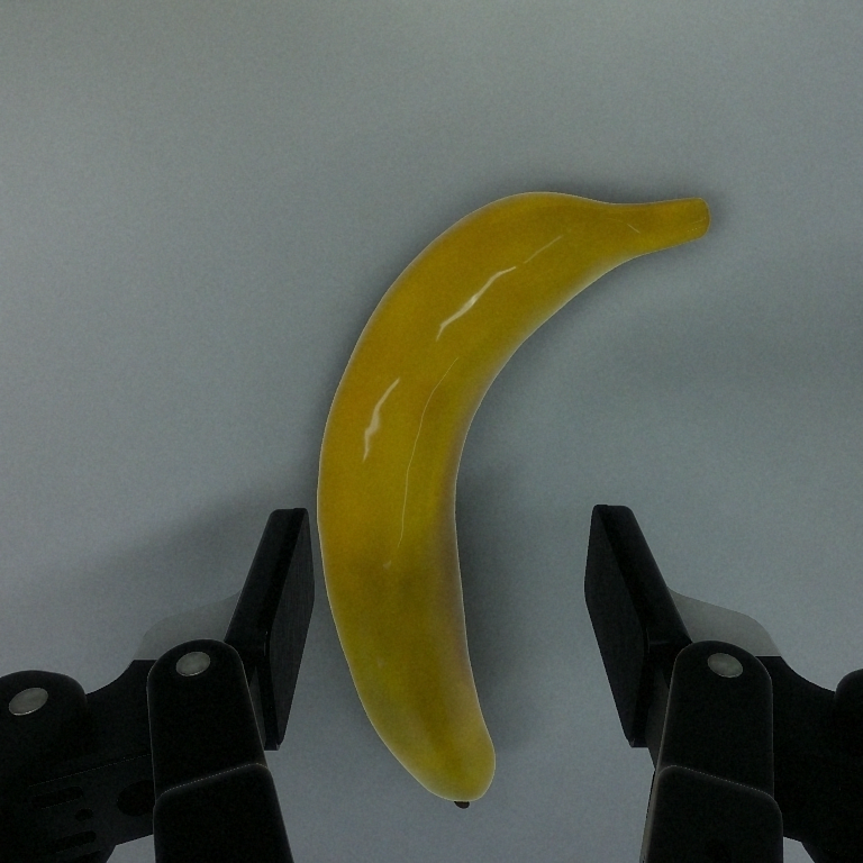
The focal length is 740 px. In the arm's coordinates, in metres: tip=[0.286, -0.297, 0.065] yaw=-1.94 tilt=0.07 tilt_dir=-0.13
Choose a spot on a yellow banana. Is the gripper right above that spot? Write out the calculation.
Yellow banana: pixel (398, 615)
Where the gripper would land: (448, 445)
Error right in the picture ≈ -0.013 m
Error up in the picture ≈ -0.046 m
Picture right, in the arm's axes = (cos(yaw), sin(yaw)) = (cos(-1.94), sin(-1.94)) = (-0.361, -0.933)
Picture up, in the arm's axes = (-sin(yaw), cos(yaw)) = (0.933, -0.361)
Move = error right * picture right + error up * picture up = -0.013 * (-0.361, -0.933) + (-0.046) * (0.933, -0.361) = (-0.038, 0.029) m
Goal = tip + move = (0.286, -0.297) + (-0.038, 0.029) = (0.248, -0.268) m
Length of the move = sqrt((-0.038)^2 + 0.029^2) = 0.048 m
Lined up (within 0.02 m)? 0.048 >= 0.02, so no
